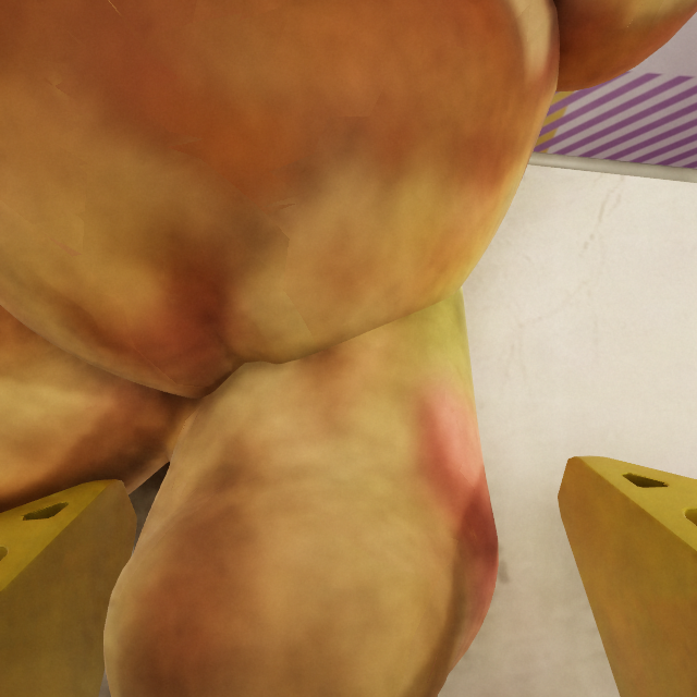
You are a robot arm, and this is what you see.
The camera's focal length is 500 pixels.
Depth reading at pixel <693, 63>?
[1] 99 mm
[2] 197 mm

2

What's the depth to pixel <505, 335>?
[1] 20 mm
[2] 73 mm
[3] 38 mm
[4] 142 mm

4

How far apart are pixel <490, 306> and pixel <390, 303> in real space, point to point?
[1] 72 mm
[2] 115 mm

1

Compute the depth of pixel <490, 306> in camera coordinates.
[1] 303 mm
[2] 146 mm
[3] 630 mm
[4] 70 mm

2

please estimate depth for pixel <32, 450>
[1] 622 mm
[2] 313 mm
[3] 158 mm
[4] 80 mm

4

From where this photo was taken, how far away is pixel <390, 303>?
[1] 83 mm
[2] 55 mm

1

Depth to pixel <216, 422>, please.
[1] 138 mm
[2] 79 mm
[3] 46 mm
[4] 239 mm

2

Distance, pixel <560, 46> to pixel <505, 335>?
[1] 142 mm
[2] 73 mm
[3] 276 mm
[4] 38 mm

2

